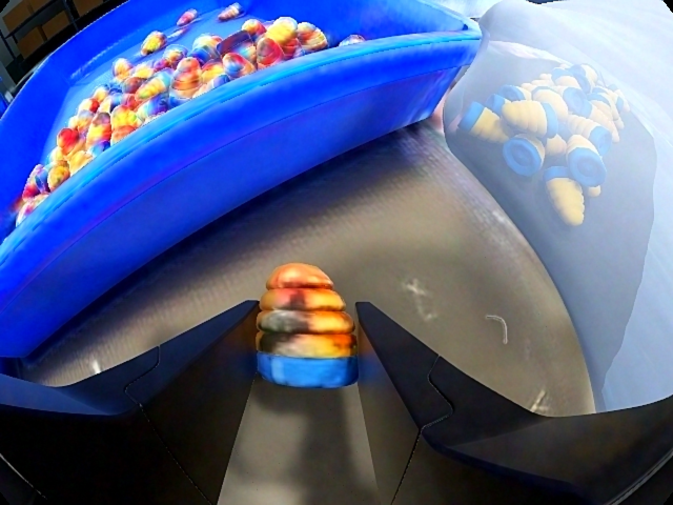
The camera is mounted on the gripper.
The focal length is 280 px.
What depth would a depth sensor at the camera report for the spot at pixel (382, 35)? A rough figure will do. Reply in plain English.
The camera sees the spot at pixel (382, 35) at a depth of 16 centimeters.

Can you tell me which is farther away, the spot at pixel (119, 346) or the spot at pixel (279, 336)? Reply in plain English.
Between the spot at pixel (119, 346) and the spot at pixel (279, 336), the more distant from the lens is the spot at pixel (119, 346).

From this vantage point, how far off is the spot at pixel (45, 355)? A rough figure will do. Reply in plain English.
The distance between the lens and the spot at pixel (45, 355) is 10 centimeters.

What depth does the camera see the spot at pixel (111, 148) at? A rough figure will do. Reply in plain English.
The camera is separated from the spot at pixel (111, 148) by 6 centimeters.

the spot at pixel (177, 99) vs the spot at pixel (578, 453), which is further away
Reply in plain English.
Of the two, the spot at pixel (177, 99) and the spot at pixel (578, 453), the farther is the spot at pixel (177, 99).

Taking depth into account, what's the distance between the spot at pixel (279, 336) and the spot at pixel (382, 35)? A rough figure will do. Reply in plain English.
Going straight from the spot at pixel (279, 336) to the spot at pixel (382, 35) covers 20 centimeters.

